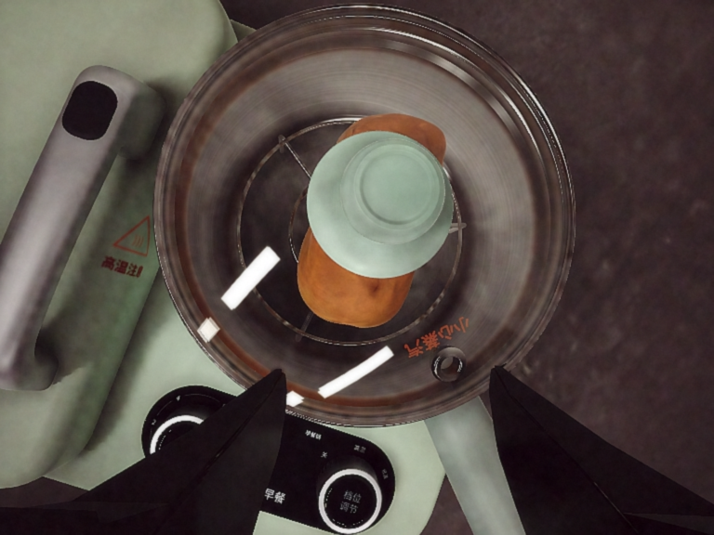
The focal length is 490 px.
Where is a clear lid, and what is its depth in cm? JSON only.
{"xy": [343, 232], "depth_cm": 15.7}
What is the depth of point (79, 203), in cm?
18.4
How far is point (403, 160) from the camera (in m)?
0.137
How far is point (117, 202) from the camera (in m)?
0.222
